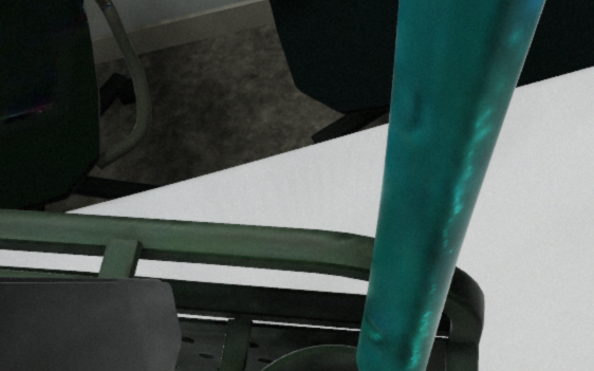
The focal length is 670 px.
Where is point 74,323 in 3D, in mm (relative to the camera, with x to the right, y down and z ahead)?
(-20, 13, 62)

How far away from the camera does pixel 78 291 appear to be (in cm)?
6.3

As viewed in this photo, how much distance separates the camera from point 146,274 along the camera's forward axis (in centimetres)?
48.0

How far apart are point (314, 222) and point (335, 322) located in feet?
0.815

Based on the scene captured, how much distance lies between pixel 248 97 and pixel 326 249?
127.5 centimetres

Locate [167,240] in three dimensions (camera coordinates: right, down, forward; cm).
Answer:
(-3.5, 1.5, 18.6)

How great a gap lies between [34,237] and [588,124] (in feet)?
1.341

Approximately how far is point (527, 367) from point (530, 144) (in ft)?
0.538

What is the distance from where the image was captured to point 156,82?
1.492 m

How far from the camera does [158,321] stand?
0.087 m

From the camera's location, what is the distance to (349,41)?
880mm

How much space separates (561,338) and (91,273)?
11.65 inches

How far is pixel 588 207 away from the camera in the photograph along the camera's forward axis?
44.8cm

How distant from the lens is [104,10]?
1.037 metres

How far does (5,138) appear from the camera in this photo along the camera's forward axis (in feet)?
2.932

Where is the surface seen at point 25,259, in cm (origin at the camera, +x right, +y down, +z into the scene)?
(-19.7, 5.5, 50.3)

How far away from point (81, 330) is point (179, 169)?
1328mm

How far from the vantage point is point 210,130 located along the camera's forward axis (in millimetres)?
1407
